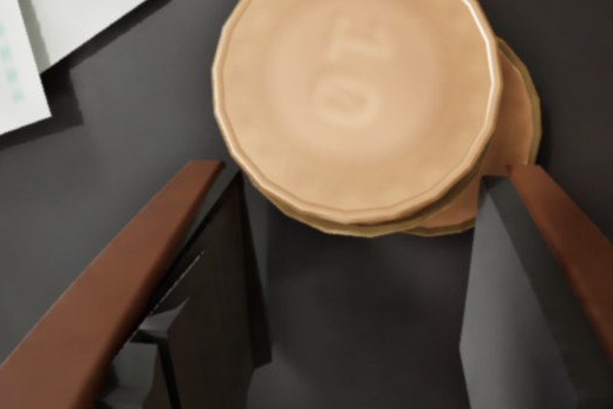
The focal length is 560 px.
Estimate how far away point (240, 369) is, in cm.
5.9
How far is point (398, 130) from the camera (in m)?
0.048
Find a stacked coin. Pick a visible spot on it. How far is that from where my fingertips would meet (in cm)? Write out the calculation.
Where the fingertips would meet: at (363, 268), depth: about 6.6 cm
Stacked coin: at (384, 92), depth: about 4.8 cm
Forward = object depth - fingertip depth = 4.8 - 6.6 = -1.8 cm
Right of the fingertips: about 0.2 cm
Down from the fingertips: about -1.7 cm
Distance = sqrt(forward^2 + right^2 + down^2) = sqrt((-1.8)^2 + 0.2^2 + (-1.7)^2) = 2.5 cm
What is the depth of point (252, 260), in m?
0.063
